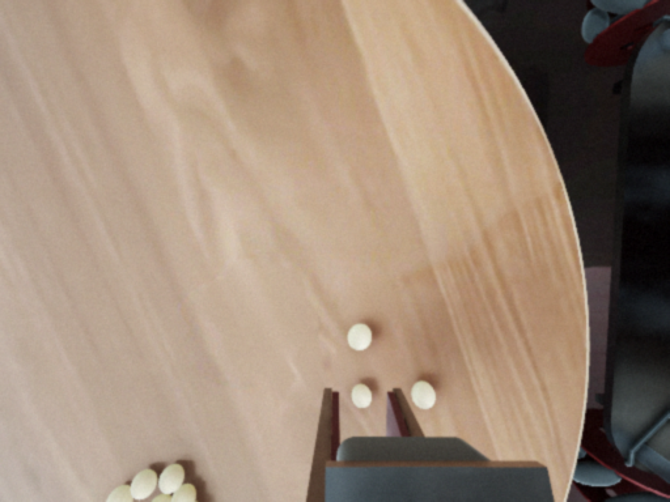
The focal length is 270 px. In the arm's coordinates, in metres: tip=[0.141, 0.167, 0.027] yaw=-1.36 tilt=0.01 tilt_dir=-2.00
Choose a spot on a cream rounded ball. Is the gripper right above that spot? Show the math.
Cream rounded ball: at (419, 390)
Going straight down, the gripper lands at: (355, 369)
Error right in the image ≈ 0.035 m
Error up in the image ≈ -0.007 m
Image right, in the arm's axes = (cos(yaw), sin(yaw)) = (cos(-1.36), sin(-1.36)) = (0.209, -0.978)
Image up, in the arm's axes = (-sin(yaw), cos(yaw)) = (0.978, 0.209)
Move = error right × image right + error up × image up = 0.035 × (0.209, -0.978) + (-0.007) × (0.978, 0.209) = (0.000, -0.036) m
New position = tip + move = (0.141, 0.167) + (0.000, -0.036) = (0.141, 0.131) m
Distance to move = √(0.000² + (-0.036)²) = 0.036 m
Lined up (within 0.02 m)? 0.036 ≥ 0.02, so no
